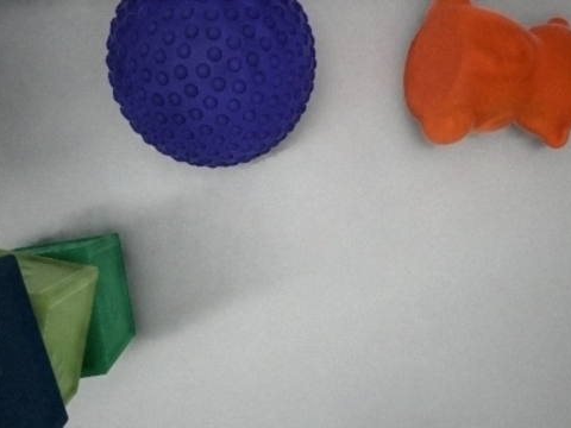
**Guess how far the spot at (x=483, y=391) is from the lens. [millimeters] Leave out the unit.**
275

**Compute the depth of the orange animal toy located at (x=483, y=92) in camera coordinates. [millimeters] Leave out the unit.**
220

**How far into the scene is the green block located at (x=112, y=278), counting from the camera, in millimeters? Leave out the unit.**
237

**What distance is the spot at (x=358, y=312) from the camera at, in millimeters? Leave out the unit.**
267

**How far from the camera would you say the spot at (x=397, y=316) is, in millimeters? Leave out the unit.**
269

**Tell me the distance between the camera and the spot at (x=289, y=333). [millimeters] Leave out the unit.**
266

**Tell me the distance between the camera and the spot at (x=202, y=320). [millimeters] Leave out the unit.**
262

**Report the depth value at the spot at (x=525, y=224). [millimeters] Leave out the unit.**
270

